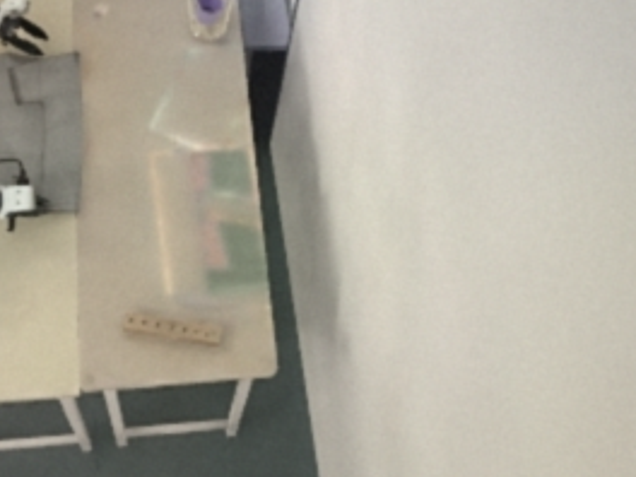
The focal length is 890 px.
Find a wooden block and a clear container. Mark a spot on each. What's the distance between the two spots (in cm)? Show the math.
Wooden block: at (201, 336), depth ≈ 177.5 cm
Clear container: at (203, 27), depth ≈ 203.9 cm
Difference across the image ≈ 69.0 cm
Depth difference = 203.9 − 177.5 = 26.4 cm
Distance = √(difference across the image² + depth difference²) = √(69.0² + 26.4²) = 73.9 cm
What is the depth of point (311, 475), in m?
2.511
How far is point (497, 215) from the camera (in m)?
1.127
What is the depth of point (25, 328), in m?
1.757
